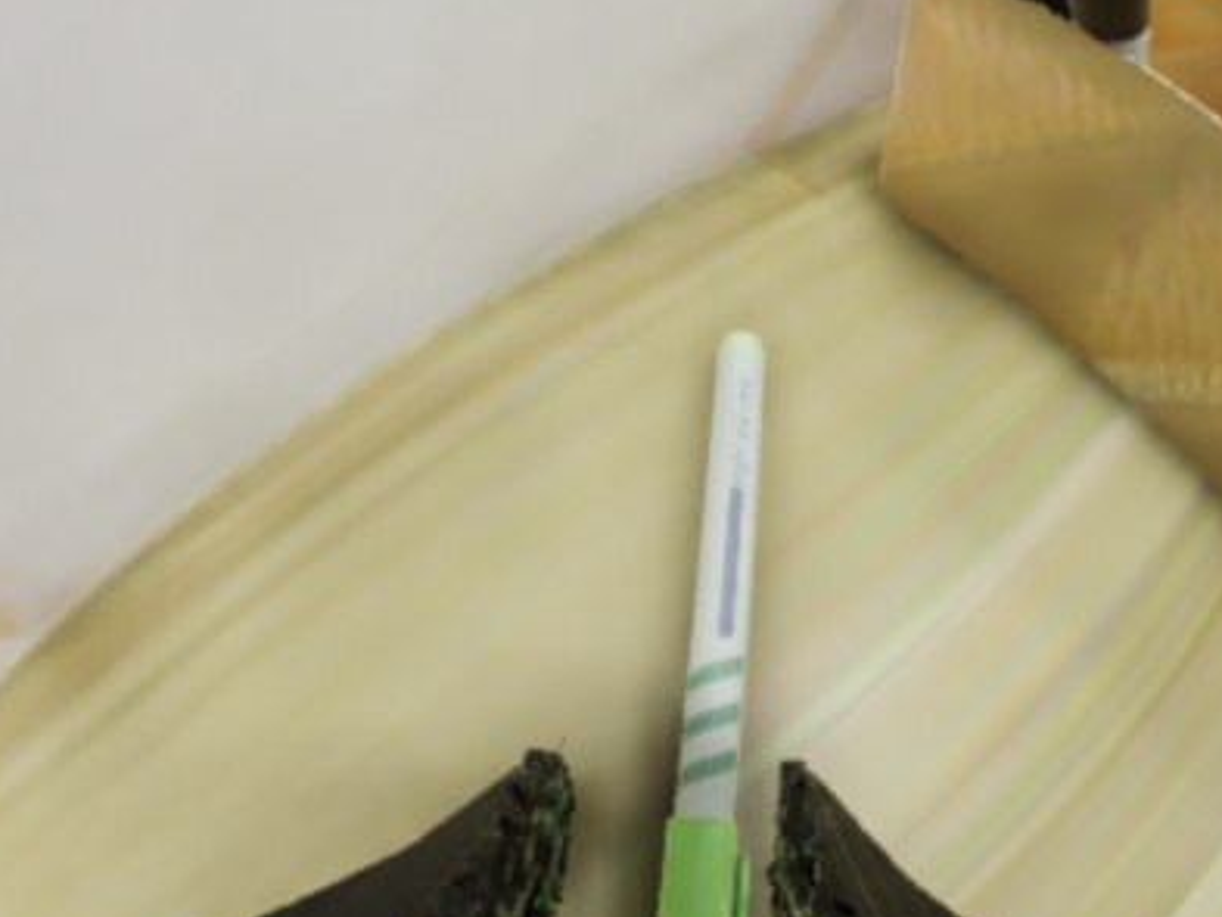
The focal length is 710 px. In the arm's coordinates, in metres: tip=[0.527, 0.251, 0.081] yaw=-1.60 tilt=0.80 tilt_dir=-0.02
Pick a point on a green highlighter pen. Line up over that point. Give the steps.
Green highlighter pen: at (722, 551)
Where the gripper would land: (677, 797)
Error right in the image ≈ 0.006 m
Error up in the image ≈ 0.046 m
Image right, in the arm's axes = (cos(yaw), sin(yaw)) = (cos(-1.60), sin(-1.60)) = (-0.029, -1.000)
Image up, in the arm's axes = (-sin(yaw), cos(yaw)) = (1.000, -0.029)
Move = error right × image right + error up × image up = 0.006 × (-0.029, -1.000) + 0.046 × (1.000, -0.029) = (0.046, -0.007) m
Target = tip + move = (0.527, 0.251) + (0.046, -0.007) = (0.573, 0.244) m
Distance to move = √(0.046² + (-0.007)²) = 0.047 m
Lined up before the move (within 0.02 m)? 0.047 ≥ 0.02, so no
